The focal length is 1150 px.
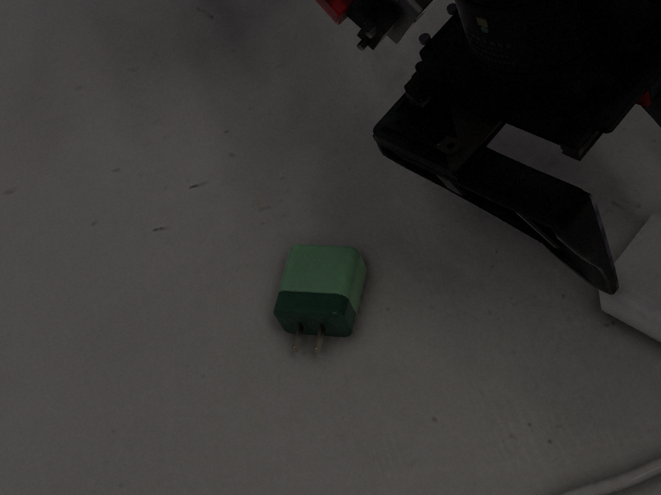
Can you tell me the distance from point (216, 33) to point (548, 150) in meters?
0.258

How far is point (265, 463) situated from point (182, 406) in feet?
0.207

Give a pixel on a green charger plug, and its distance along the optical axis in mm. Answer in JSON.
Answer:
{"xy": [314, 310], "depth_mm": 617}

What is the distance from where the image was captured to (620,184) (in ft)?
2.105

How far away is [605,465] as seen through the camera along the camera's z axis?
0.557 metres

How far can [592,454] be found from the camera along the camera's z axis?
0.561 meters

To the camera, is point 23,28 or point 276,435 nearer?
point 276,435

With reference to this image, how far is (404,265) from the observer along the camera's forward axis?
0.650 meters

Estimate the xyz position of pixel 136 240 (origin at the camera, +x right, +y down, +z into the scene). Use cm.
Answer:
(-11.9, -0.5, 71.2)

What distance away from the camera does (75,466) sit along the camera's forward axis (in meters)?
0.635

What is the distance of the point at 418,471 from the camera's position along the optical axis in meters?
0.581

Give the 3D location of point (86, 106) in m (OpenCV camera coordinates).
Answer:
(-0.166, -0.096, 0.788)

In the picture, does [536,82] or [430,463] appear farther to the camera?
[430,463]

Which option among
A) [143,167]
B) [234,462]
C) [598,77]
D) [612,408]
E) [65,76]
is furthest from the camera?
[65,76]

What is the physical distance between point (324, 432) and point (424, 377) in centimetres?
6.0

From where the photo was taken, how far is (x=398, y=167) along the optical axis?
68.9 centimetres

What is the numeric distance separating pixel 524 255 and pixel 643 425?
0.391ft

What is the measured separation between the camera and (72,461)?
63.8 centimetres
